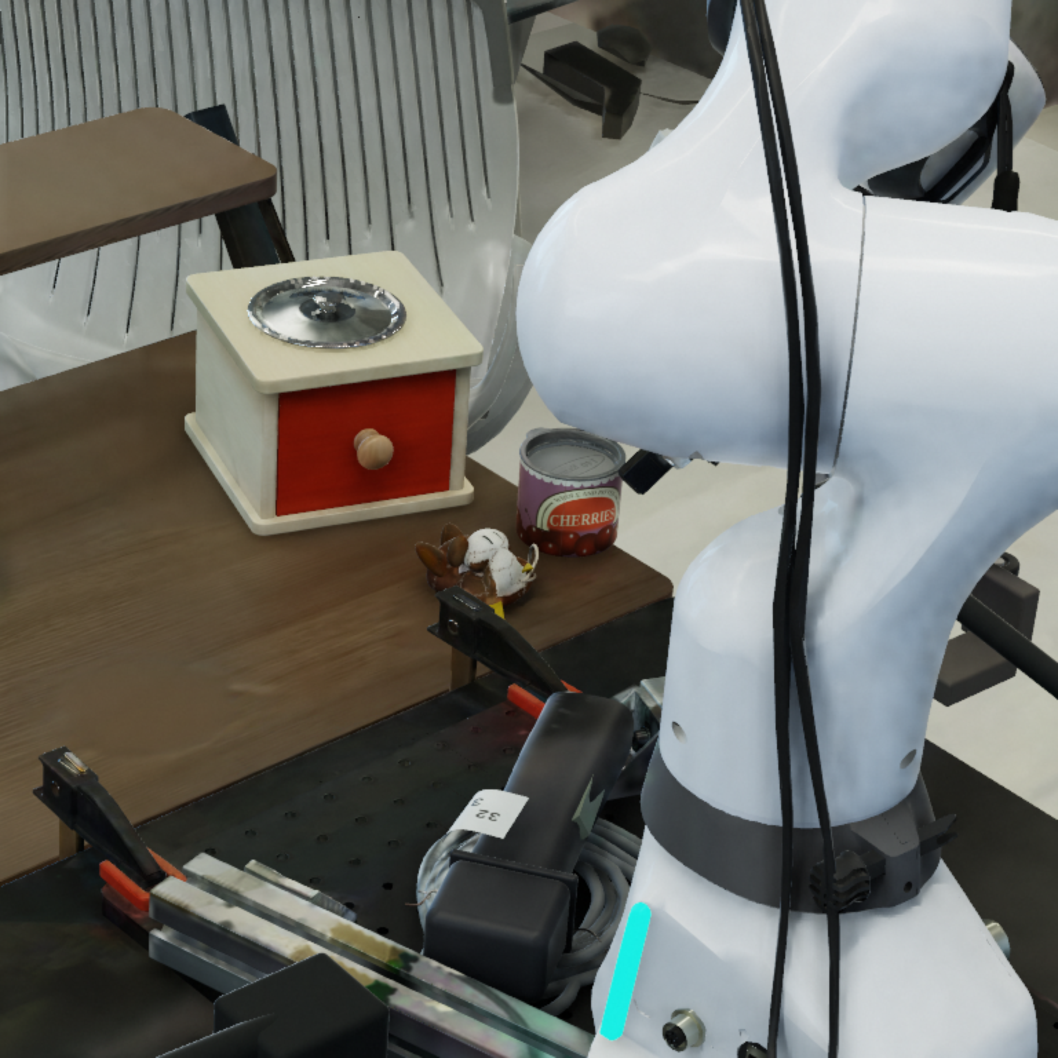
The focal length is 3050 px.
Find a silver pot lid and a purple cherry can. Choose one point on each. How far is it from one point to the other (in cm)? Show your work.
Silver pot lid: pixel (342, 306), depth ≈ 190.3 cm
Purple cherry can: pixel (542, 517), depth ≈ 187.0 cm
Difference in the image plane ≈ 18.1 cm
Depth difference = 190.3 − 187.0 = 3.3 cm
Straight-line distance = √(difference in the image plane² + depth difference²) = √(18.1² + 3.3²) = 18.4 cm
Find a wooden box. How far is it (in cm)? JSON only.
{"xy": [409, 436], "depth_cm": 188.9}
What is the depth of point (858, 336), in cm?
113.3
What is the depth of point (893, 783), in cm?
124.4
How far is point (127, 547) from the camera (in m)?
1.86
